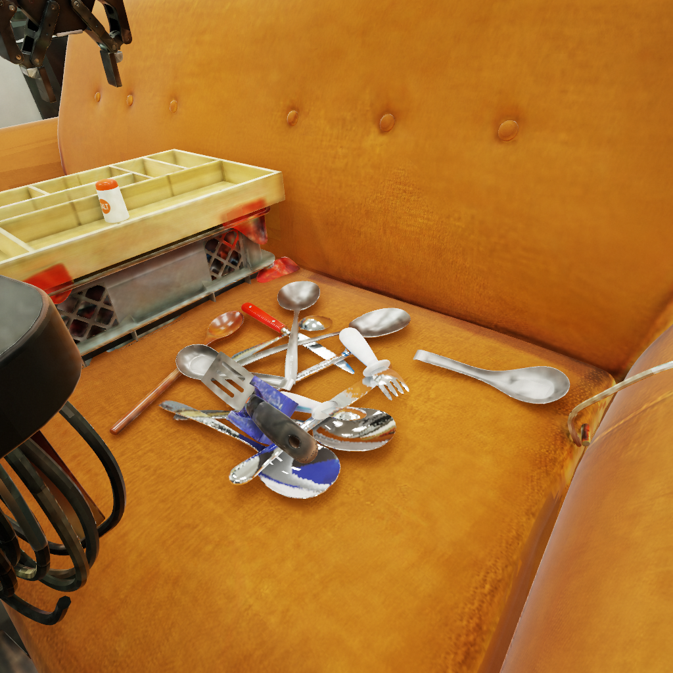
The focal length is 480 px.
The spot at (x=248, y=225) to the metal spoon at (x=535, y=388), how far, in mm?

461

how far between the white bottle at (x=110, y=194) and the spot at (x=83, y=241)
Give it in mm.

146

depth of the metal spoon at (x=535, y=388)
Give it in mm.

496

what is distance of the spot at (x=83, y=241) to the camera
Give it in mm.

553

Given the white bottle at (x=110, y=194) and the white handled fork at (x=374, y=367), return the one closer to the camera.

white handled fork

Which lies at the greater depth: the spot at (x=166, y=379) or the spot at (x=248, y=225)?

spot at (x=248, y=225)

From this vantage point, how far off is the wooden spoon at (x=222, y=328), in mm?

651

I'd like the distance from the camera to the spot at (x=54, y=18). Give it in mm.

515

